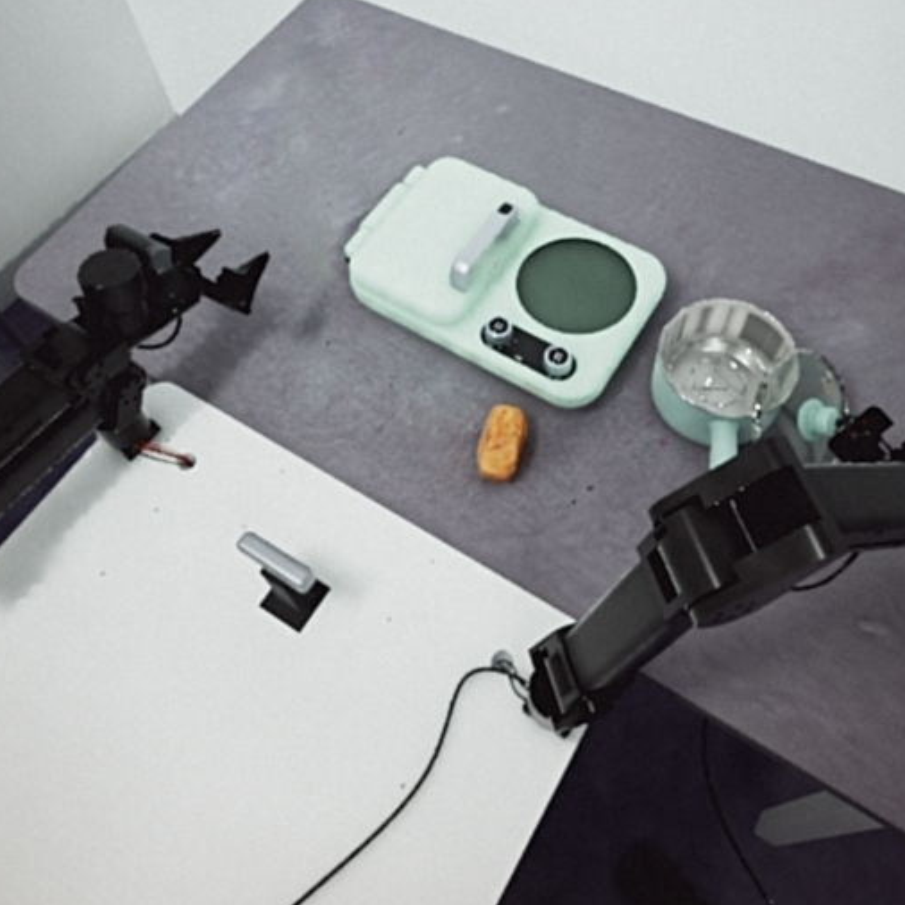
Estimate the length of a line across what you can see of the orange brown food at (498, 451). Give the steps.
Actual size ≈ 8.9 cm
Endpoints: (490, 479), (512, 408)
Size in pixels = √((512 - 490)² + (479 - 408)²) = 74 px
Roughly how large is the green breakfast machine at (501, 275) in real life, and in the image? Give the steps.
Actual size ≈ 39.1 cm
Endpoints: (373, 209), (631, 344)
Size in pixels = √((631 - 373)² + (344 - 209)²) = 291 px
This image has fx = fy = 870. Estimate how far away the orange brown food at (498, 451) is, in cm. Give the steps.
Depth = focal length × actual size / size in pixels = 870 × 8.9 / 74 = 104.6 cm
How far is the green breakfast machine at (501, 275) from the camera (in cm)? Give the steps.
Depth = focal length × actual size / size in pixels = 870 × 39.1 / 291 = 116.9 cm
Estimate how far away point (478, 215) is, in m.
1.15
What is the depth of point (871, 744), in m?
0.87
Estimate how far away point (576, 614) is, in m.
0.96
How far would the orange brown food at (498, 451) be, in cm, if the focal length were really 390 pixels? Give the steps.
Depth = focal length × actual size / size in pixels = 390 × 8.9 / 74 = 46.9 cm
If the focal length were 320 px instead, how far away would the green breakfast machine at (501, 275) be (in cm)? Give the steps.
Depth = focal length × actual size / size in pixels = 320 × 39.1 / 291 = 43.0 cm
